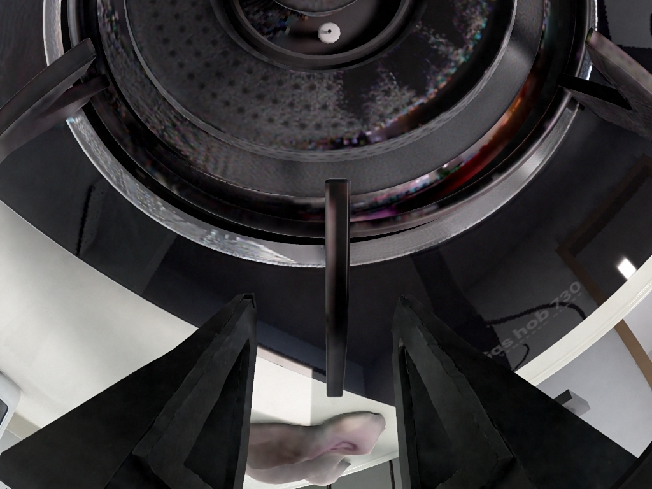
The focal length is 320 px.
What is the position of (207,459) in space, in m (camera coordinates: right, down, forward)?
(-0.032, 0.058, 0.069)

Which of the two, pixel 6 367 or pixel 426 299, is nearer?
pixel 426 299

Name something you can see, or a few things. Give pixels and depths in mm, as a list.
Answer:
- stove burner (219, 106): 76 mm
- crumpled cloth (277, 447): 247 mm
- gas hob (52, 89): 44 mm

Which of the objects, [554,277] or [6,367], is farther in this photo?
[6,367]

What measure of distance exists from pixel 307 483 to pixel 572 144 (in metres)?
0.506

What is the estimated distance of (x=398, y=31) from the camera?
79 millimetres

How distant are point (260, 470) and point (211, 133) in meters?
0.354

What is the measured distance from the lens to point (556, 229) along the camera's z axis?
126 millimetres

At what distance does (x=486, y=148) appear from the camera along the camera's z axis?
0.366 ft

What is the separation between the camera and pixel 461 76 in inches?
2.78

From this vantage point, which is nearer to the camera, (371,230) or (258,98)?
(258,98)

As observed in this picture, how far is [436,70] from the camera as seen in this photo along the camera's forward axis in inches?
2.83

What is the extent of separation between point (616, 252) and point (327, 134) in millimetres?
182

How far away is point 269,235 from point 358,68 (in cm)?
7.4

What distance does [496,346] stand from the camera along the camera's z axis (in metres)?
0.175

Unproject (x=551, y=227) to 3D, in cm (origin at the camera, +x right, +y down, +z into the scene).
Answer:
(10.7, -0.8, 12.5)

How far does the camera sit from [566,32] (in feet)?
0.270

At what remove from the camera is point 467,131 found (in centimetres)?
8.7
